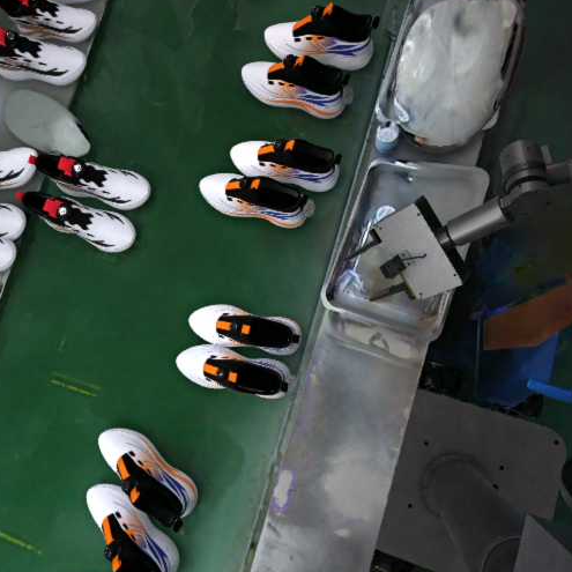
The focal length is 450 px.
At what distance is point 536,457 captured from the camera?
4.286 ft

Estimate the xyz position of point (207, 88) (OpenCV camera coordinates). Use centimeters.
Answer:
(-20.5, -51.5, 118.3)

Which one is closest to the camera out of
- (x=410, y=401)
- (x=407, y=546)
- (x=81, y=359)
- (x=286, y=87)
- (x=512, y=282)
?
(x=410, y=401)

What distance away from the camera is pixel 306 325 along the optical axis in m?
1.055

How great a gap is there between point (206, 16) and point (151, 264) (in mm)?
681

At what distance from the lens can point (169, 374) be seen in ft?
3.575

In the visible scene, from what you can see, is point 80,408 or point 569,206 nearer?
point 80,408

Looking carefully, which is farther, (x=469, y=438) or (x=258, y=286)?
(x=469, y=438)

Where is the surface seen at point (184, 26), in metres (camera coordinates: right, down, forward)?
(-0.273, -0.699, 1.220)

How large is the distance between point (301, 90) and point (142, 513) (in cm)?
103.3

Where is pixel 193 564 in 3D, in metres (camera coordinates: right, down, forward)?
(-0.207, 0.624, 1.019)

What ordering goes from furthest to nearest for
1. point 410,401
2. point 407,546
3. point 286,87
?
point 407,546 > point 286,87 > point 410,401

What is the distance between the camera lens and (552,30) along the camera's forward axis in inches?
69.68

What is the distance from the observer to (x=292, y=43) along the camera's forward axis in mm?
1096

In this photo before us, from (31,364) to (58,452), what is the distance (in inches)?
9.00

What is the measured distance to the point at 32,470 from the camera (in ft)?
3.638

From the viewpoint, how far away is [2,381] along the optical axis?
3.789 feet

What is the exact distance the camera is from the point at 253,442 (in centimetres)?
103.6

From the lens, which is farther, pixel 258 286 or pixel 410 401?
pixel 258 286

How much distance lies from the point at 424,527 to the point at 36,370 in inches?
45.65

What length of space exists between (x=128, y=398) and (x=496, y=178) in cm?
149.9

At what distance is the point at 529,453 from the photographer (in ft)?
4.299

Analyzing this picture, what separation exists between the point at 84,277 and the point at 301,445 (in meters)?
0.681
